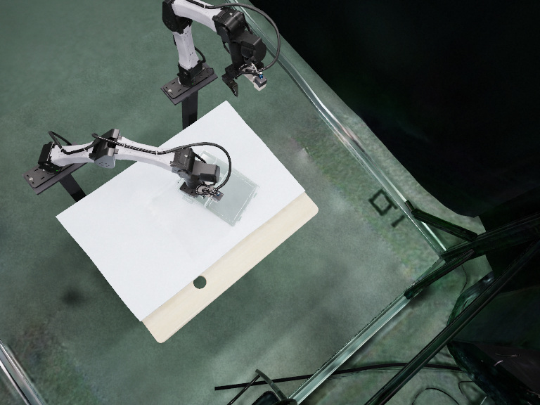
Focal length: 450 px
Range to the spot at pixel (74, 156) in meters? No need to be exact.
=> 1.5
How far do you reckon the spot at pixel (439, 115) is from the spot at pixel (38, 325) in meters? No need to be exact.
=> 2.1
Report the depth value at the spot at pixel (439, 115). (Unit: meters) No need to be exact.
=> 2.1
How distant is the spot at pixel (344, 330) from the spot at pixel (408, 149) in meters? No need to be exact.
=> 1.0
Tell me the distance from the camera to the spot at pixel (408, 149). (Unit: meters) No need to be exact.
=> 2.4
